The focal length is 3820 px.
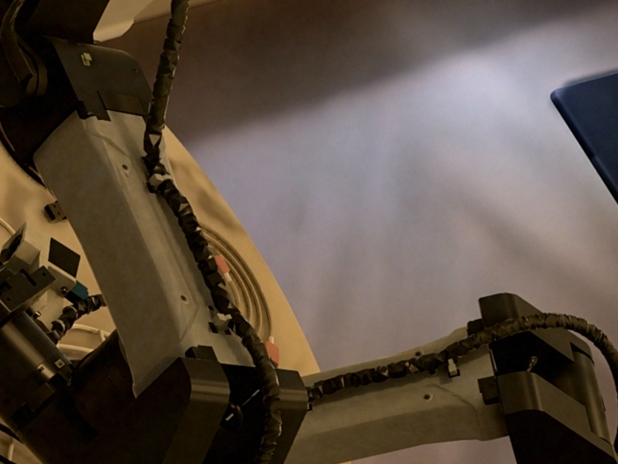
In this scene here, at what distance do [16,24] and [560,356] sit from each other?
1.609 ft

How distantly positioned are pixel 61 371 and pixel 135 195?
1.029ft

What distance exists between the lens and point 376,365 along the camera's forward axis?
2441 mm

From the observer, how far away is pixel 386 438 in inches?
96.09

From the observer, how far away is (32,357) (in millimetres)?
2402

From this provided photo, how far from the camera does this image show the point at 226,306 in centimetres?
208.3

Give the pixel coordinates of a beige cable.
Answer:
[276,359]

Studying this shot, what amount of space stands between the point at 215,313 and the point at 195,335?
2.9 centimetres

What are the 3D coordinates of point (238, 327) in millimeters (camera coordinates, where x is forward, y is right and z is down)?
(2076, -38, 52)

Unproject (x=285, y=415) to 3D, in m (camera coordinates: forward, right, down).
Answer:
(2.085, -0.013, 0.100)

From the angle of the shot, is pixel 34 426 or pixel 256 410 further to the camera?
pixel 34 426

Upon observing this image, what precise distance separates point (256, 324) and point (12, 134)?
684 millimetres

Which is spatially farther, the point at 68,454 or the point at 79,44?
the point at 68,454

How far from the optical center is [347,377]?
7.947ft

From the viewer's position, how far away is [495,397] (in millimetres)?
2409

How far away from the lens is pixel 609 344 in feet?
8.09

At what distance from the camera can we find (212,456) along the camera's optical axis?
2117 millimetres

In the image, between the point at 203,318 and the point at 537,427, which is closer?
the point at 203,318
